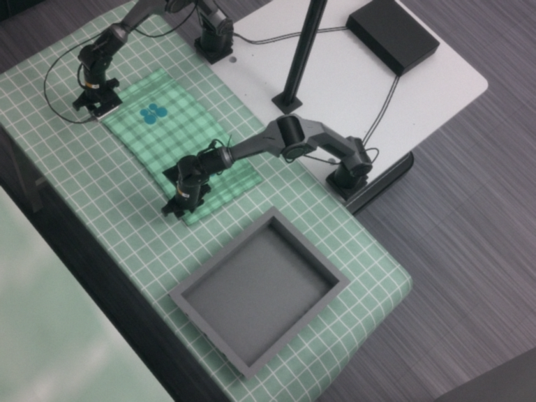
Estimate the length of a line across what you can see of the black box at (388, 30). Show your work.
True size ≈ 26.7 cm
Edges: (363, 6), (421, 62)
Size in the image = √((421 − 363)² + (62 − 6)²) = 81 px
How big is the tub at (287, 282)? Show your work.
True size ≈ 37.8 cm
Edges: (207, 337), (310, 241)
Size in the image = √((310 − 207)² + (337 − 241)²) = 141 px
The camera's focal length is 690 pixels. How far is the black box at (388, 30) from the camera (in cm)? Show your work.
Depth = focal length × true size / size in the image = 690 × 26.7 / 81 = 227.4 cm
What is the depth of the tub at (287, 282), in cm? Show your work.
Depth = focal length × true size / size in the image = 690 × 37.8 / 141 = 185.0 cm
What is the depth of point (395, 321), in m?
2.664
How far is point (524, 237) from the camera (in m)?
2.921
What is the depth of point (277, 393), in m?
1.728
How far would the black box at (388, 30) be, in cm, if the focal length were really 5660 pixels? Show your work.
Depth = focal length × true size / size in the image = 5660 × 26.7 / 81 = 1865.7 cm
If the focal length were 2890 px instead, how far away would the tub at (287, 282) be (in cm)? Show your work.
Depth = focal length × true size / size in the image = 2890 × 37.8 / 141 = 774.8 cm
